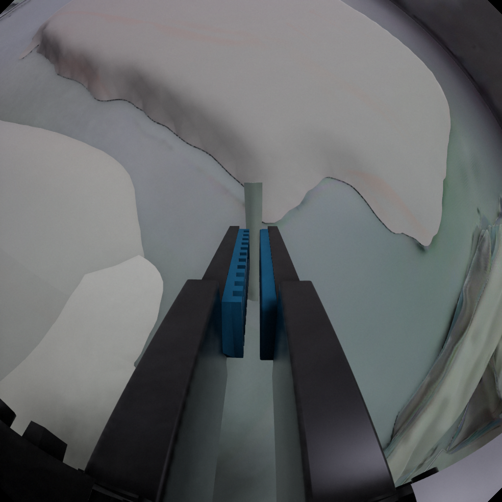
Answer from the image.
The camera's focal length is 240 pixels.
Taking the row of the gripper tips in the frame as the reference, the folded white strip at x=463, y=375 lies below it.
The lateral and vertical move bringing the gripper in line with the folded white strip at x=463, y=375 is 22.1 centimetres right and 14.5 centimetres down.
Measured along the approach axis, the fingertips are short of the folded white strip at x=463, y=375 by 1.2 centimetres.
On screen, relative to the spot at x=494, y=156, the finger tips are lower.
